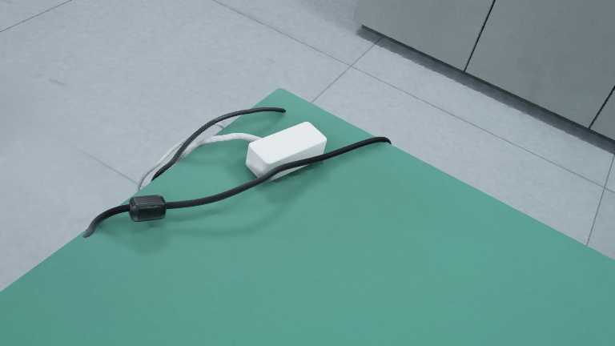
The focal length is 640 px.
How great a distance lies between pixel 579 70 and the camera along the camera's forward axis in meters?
1.81

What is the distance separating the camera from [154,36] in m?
1.88

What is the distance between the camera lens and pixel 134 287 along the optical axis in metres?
0.36

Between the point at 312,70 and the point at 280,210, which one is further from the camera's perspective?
the point at 312,70

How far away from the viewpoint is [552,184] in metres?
1.73

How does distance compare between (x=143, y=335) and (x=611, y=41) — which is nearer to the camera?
(x=143, y=335)

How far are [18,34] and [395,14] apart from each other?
1094 millimetres

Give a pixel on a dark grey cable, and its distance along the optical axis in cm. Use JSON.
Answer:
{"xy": [283, 110], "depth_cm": 49.9}

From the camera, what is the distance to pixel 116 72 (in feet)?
5.65

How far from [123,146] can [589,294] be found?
127.2cm

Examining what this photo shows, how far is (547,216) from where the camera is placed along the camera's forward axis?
163.2 cm

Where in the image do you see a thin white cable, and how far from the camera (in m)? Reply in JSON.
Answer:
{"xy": [149, 171], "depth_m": 0.423}

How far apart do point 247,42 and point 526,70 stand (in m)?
0.83

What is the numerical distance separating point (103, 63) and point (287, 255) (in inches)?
58.58

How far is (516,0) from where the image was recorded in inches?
70.47

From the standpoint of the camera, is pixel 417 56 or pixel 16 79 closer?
pixel 16 79

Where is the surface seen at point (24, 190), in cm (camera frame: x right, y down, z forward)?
(-60.1, 3.7, 136.8)

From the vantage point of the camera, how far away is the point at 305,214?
42.5 centimetres

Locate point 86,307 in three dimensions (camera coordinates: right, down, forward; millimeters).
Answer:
(-118, 72, 344)
